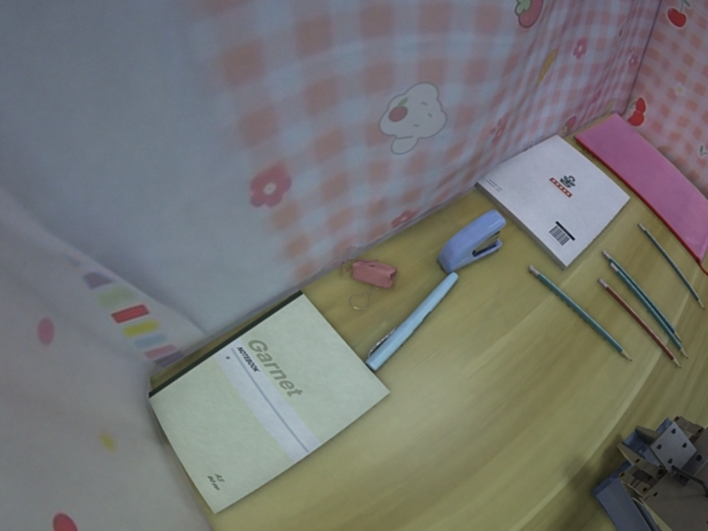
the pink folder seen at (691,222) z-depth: 40 cm
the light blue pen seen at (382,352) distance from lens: 33 cm
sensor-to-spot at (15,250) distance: 13 cm
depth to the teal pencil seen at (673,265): 36 cm
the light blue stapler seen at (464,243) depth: 35 cm
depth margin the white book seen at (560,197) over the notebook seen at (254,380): 10 cm
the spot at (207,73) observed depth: 16 cm
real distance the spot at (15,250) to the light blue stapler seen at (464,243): 40 cm
